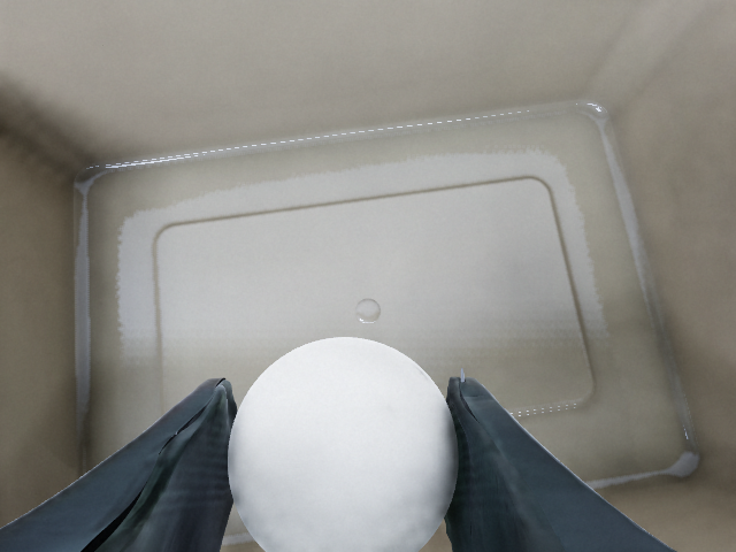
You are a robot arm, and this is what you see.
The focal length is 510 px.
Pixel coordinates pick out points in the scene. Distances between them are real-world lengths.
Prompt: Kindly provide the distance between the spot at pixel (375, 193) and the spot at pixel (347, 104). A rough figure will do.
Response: About 4cm, straight-line.

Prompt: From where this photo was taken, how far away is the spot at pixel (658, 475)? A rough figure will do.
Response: Roughly 20cm.

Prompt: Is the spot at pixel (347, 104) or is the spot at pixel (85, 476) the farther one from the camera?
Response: The spot at pixel (347, 104) is the more distant one.

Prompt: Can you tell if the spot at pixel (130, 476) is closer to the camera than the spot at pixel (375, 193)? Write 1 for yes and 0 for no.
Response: 1

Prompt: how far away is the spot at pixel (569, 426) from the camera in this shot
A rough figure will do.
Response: Close to 20cm.

